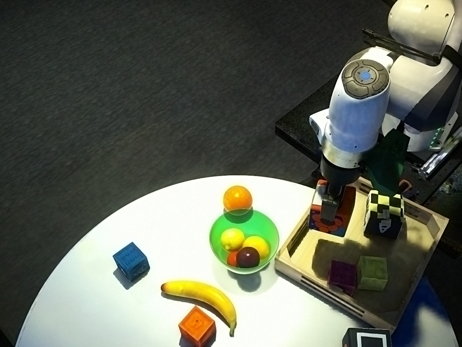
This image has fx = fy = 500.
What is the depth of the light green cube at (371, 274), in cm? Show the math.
Physical size ~ 7.4 cm
Endpoints: (370, 289), (373, 256)
Apparent size = sqrt((373 - 370)**2 + (289 - 256)**2) = 33 px
Distance = focal length * physical size / apparent size = 500 * 7.4 / 33 = 112.1 cm
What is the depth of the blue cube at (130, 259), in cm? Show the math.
Physical size ~ 7.6 cm
Endpoints: (122, 248), (141, 274)
Apparent size = sqrt((141 - 122)**2 + (274 - 248)**2) = 32 px
Distance = focal length * physical size / apparent size = 500 * 7.6 / 32 = 118.8 cm
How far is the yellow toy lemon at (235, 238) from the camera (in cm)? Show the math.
Physical size ~ 5.6 cm
Endpoints: (220, 242), (244, 237)
Apparent size = sqrt((244 - 220)**2 + (242 - 237)**2) = 25 px
Distance = focal length * physical size / apparent size = 500 * 5.6 / 25 = 112.0 cm
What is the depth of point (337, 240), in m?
1.16
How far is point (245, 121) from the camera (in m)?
2.83
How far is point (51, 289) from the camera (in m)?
1.11
